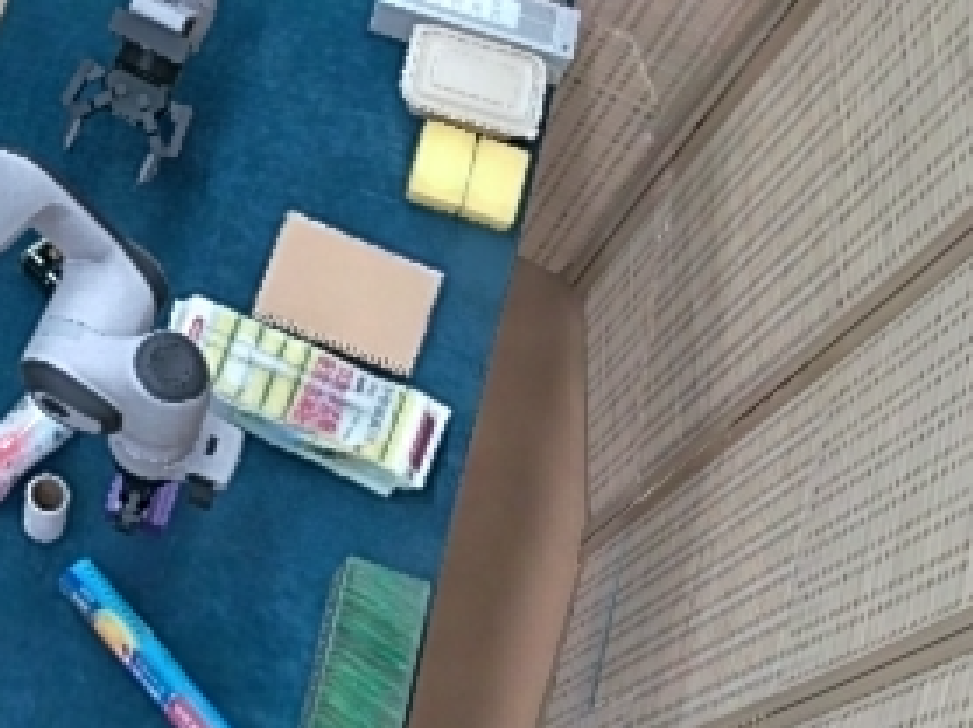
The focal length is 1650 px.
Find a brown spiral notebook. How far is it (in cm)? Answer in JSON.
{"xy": [355, 288], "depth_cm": 203.4}
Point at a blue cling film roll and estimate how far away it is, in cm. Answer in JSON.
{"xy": [131, 642], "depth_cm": 183.0}
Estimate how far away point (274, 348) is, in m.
1.931
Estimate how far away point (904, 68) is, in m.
1.884
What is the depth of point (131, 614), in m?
1.844
